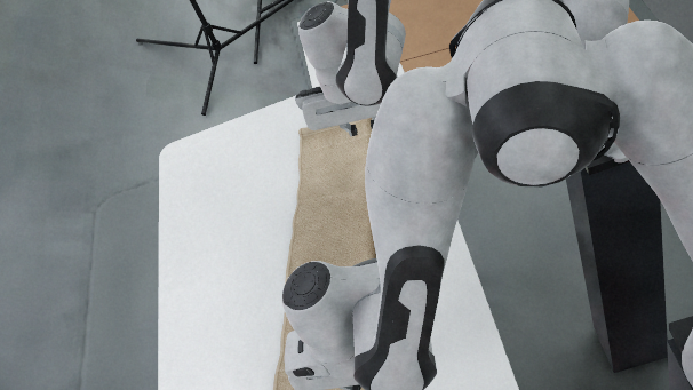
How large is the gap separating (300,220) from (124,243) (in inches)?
58.62

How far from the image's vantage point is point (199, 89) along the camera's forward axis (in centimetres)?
328.3

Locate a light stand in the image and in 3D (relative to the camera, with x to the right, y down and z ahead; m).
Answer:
(205,26), at (-0.585, -0.696, 3.158)

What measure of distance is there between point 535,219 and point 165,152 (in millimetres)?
1154

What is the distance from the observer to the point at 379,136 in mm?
746

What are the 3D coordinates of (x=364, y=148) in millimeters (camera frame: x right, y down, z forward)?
(37, -97, 1580)

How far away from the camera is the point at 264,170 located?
1659 millimetres

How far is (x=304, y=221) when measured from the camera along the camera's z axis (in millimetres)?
1512

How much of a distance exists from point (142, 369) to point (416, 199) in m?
1.885

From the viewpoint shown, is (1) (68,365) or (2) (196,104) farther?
(2) (196,104)

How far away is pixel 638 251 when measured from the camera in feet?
5.217

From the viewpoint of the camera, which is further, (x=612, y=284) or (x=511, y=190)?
(x=511, y=190)

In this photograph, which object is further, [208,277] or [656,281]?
[656,281]

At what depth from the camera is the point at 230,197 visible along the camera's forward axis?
164.3 centimetres

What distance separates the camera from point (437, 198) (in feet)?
2.495

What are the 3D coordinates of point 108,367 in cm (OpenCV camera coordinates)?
(-76.9, 55.7, 246.1)

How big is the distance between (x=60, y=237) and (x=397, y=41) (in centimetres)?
207.2

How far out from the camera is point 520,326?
6.981 ft
